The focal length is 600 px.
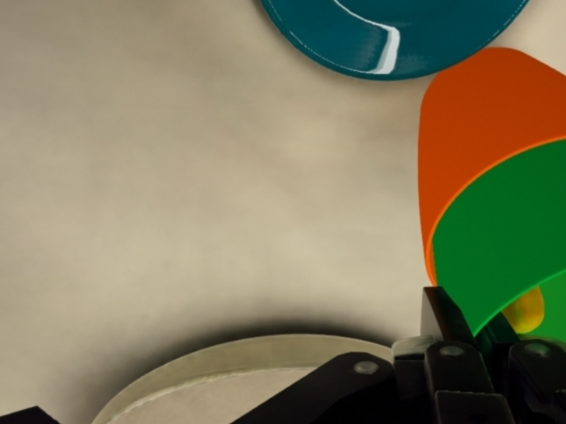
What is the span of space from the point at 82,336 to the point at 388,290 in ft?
0.53

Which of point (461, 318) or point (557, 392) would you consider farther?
point (461, 318)

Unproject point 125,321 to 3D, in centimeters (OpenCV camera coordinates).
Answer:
(-8.1, 5.7, 31.6)

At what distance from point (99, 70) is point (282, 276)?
0.432 feet

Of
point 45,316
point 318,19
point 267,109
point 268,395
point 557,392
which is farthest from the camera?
point 268,395

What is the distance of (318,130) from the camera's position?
0.24 meters

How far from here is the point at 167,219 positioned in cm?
27.1

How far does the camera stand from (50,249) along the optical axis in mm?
280

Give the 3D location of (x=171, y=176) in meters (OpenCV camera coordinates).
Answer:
(-0.047, -0.015, 0.256)

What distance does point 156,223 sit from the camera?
272mm

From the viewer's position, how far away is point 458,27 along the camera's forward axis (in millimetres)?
208

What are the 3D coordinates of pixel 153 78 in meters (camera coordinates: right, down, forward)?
(-0.048, -0.049, 0.225)

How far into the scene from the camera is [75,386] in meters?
0.35

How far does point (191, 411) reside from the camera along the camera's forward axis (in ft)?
1.20

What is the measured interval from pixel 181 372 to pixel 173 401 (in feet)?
0.22

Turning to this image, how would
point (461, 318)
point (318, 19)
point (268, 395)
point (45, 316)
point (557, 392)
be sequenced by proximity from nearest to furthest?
point (557, 392), point (461, 318), point (318, 19), point (45, 316), point (268, 395)

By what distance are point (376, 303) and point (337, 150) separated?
0.10 meters

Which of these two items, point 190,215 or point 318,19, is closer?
point 318,19

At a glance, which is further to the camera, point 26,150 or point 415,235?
point 415,235

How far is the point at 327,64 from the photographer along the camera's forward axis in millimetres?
211

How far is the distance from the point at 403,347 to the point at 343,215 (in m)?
0.14

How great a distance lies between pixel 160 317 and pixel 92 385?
74 millimetres

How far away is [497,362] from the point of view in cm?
12.9
